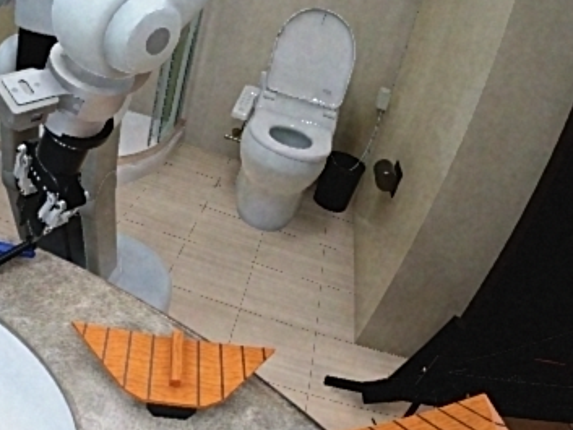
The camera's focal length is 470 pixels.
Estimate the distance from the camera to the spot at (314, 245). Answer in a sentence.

Relative to the camera, the spot at (314, 245) sits at a depth of 2.22 m.

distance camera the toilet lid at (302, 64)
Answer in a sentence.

The toilet lid at (302, 64) appears at a camera distance of 2.14 m.

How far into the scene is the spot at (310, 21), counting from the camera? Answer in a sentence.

The spot at (310, 21) appears at a camera distance of 2.07 m.

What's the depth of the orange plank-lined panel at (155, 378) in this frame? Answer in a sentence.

The orange plank-lined panel at (155, 378) appears at a camera distance of 0.42 m.

